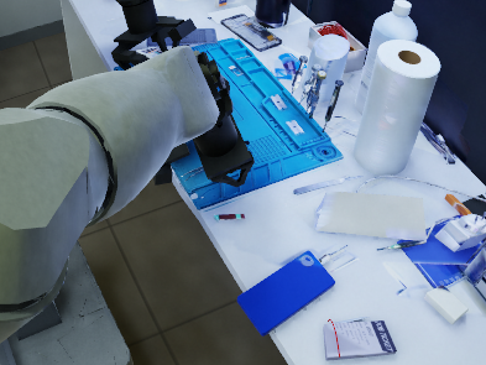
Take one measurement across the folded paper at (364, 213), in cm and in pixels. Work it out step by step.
True size ≈ 18.3 cm
Edges: (315, 209), (423, 219)
Size in pixels = √((423 − 315)² + (219 − 209)²) = 108 px
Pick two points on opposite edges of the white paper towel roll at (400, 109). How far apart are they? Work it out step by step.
True size ≈ 10.3 cm
Edges: (366, 100), (423, 115)
Size in pixels = √((423 − 366)² + (115 − 100)²) = 59 px
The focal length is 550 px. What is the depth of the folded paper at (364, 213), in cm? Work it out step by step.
Distance = focal length × true size ÷ size in pixels = 550 × 18.3 ÷ 108 = 93.2 cm
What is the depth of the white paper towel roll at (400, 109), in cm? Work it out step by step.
Distance = focal length × true size ÷ size in pixels = 550 × 10.3 ÷ 59 = 96.0 cm
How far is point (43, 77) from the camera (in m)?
2.28
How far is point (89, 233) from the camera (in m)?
1.76
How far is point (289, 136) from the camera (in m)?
1.03
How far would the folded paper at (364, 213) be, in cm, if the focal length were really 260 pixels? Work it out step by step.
Distance = focal length × true size ÷ size in pixels = 260 × 18.3 ÷ 108 = 44.1 cm
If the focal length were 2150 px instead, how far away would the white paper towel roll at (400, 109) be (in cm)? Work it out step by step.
Distance = focal length × true size ÷ size in pixels = 2150 × 10.3 ÷ 59 = 375.3 cm
